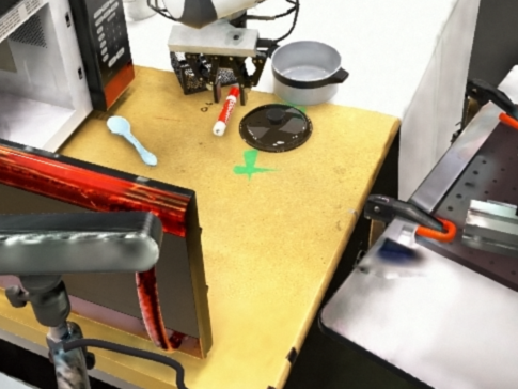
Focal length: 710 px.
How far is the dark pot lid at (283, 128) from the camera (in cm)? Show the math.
Real size ≈ 12.3 cm
Opposite edges: (239, 128), (312, 128)
Size in pixels = 312 - 239 = 73 px
Distance = focal length * real size / size in pixels = 710 * 12.3 / 73 = 119.6 cm
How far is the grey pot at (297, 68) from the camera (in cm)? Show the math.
Real size ≈ 12.0 cm
Opposite edges: (272, 78), (341, 67)
Size in pixels = sqrt((341 - 272)^2 + (78 - 67)^2) = 70 px
Distance = focal length * real size / size in pixels = 710 * 12.0 / 70 = 121.7 cm
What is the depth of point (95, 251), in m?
0.459
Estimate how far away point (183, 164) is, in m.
1.155
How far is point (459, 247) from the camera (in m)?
0.829
